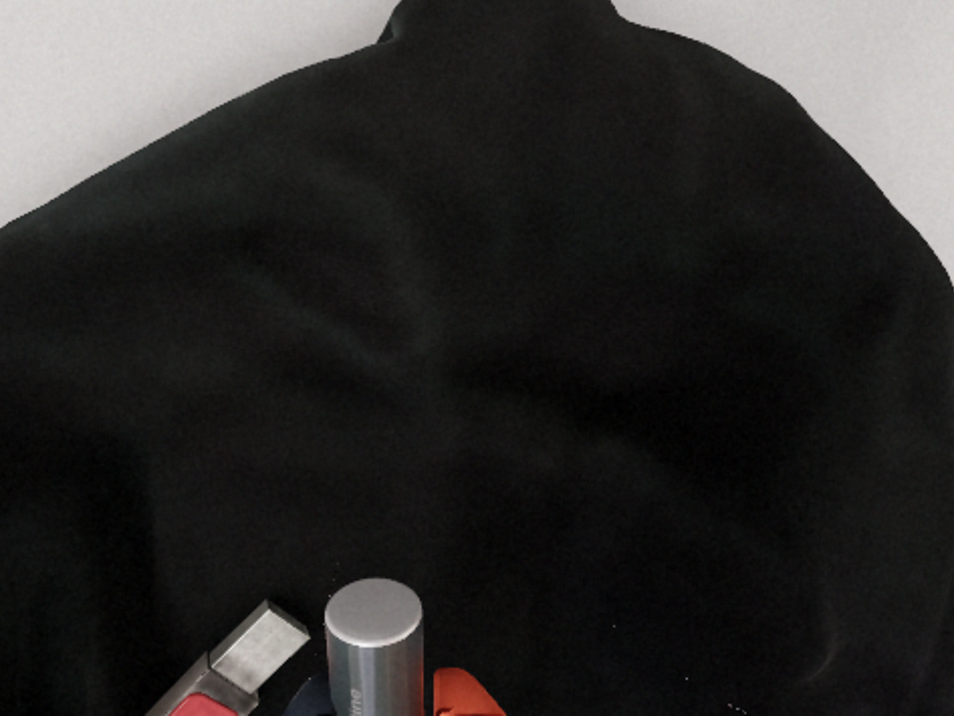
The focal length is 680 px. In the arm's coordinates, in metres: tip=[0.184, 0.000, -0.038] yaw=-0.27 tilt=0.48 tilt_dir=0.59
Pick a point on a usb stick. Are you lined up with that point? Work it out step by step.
Usb stick: at (261, 640)
Going straight down, the gripper lands at: (363, 545)
Gap right in the picture ~ -0.024 m
Gap up in the picture ~ -0.015 m
Picture right, in the arm's axes = (cos(yaw), sin(yaw)) = (cos(-0.27), sin(-0.27)) = (0.964, -0.267)
Picture up, in the arm's axes = (-sin(yaw), cos(yaw)) = (0.267, 0.964)
Move = gap right * picture right + gap up * picture up = -0.024 * (0.964, -0.267) + (-0.015) * (0.267, 0.964) = (-0.027, -0.008) m
Goal = tip + move = (0.184, 0.000) + (-0.027, -0.008) = (0.157, -0.008) m
Length of the move = sqrt((-0.027)**2 + (-0.008)**2) = 0.028 m
Lined up (within 0.02 m)? 0.028 >= 0.02, so no
